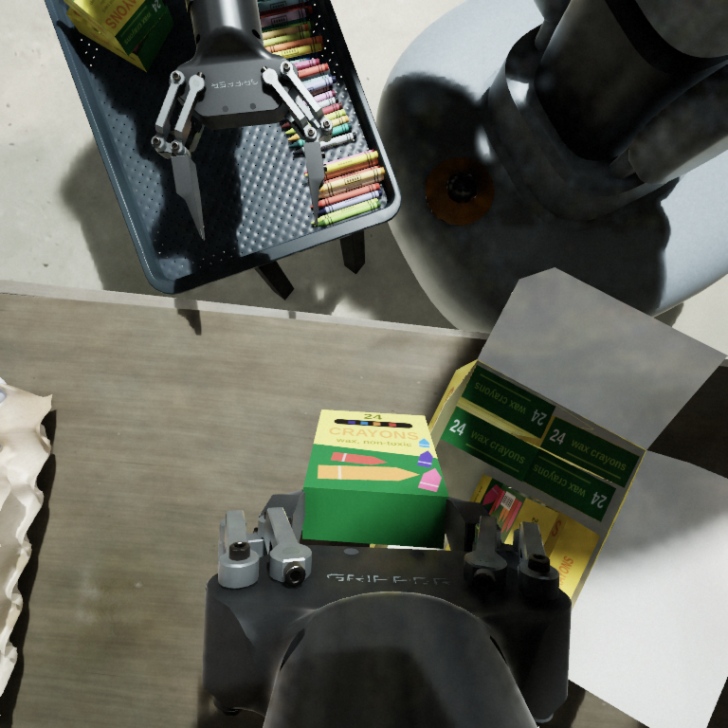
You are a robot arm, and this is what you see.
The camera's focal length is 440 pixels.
> Let me know how far beyond the point at <520, 554> the point at <282, 227> sits along the viewing direction. Answer in centimetres. A rough figure will do. Leave out the unit.
39
> From the camera, how far is the point at <398, 674>, in centimetres? A rough figure will do. Leave out the unit.
6
> Could you estimate how far the crayon pack @ <374, 488> is from the camera, in centimetres? A rough figure will do. Leave out the unit.
21
> In this image, which is closer: the point at <503, 664> or the point at <686, 340>?
point at <503, 664>
> does the point at <620, 566> sit further than 50 cm away from the lens
Reply YES or NO.
NO
> Depth estimate for the point at <633, 158>, please. Answer in centimetres. A rough figure will do. Leave out the unit.
47
> I'd like to know the distance between the crayon pack @ <374, 488> and the point at <520, 554>. Answer in centimetres. A rough figure will do. Leave out the unit.
8
